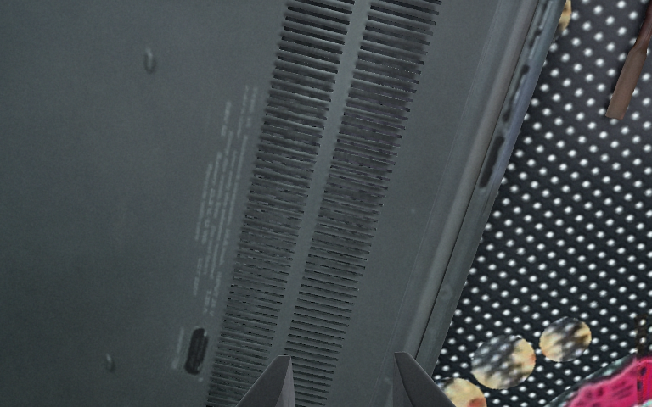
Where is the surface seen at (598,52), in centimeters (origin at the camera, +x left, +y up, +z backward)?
(-9.8, 5.4, -18.7)

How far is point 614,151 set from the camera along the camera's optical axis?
0.20 metres

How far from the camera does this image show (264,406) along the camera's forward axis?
0.08m

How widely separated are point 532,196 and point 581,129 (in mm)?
30

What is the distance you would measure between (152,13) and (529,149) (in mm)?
142

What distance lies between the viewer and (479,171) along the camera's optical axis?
0.17 metres

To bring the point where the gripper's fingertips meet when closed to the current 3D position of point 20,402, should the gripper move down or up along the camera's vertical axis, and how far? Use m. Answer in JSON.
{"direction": "down", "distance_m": 0.041}

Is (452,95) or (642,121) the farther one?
(642,121)

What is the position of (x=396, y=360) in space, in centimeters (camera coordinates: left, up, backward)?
(-1.4, -3.1, -10.2)

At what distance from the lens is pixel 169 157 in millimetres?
173

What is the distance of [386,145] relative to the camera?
17.1 centimetres

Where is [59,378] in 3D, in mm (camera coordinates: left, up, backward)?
(103, -67, -200)

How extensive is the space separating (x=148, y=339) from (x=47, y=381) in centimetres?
4.5

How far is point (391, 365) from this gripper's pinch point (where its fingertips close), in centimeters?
9.1

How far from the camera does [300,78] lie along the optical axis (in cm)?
16.4

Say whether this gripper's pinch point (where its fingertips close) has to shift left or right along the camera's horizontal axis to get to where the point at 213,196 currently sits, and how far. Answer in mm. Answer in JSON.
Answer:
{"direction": "left", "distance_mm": 42}

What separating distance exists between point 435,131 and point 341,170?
0.03m

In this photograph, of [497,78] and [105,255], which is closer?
[497,78]

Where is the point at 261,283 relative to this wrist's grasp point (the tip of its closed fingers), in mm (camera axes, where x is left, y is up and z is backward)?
(27, 8, -78)

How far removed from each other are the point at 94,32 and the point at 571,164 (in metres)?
0.17

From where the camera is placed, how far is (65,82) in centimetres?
16.6

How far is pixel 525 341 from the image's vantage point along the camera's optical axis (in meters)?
0.23

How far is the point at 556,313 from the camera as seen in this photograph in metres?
0.22

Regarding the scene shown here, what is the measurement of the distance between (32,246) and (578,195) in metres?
0.20
